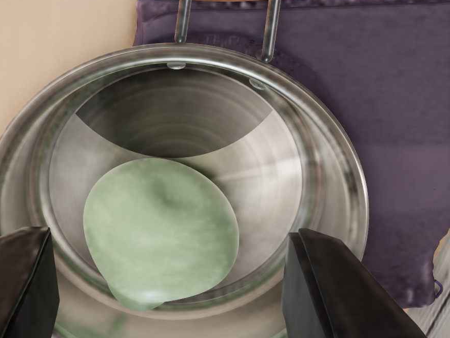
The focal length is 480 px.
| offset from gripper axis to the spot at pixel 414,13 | right by 2.5 inches / up by 2.0 inches |
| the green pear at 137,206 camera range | 4.4 inches |
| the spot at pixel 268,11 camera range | 4.0 inches |
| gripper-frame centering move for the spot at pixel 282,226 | right by 1.3 inches / down by 0.7 inches |
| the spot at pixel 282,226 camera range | 6.0 inches |
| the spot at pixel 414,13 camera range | 5.0 inches |
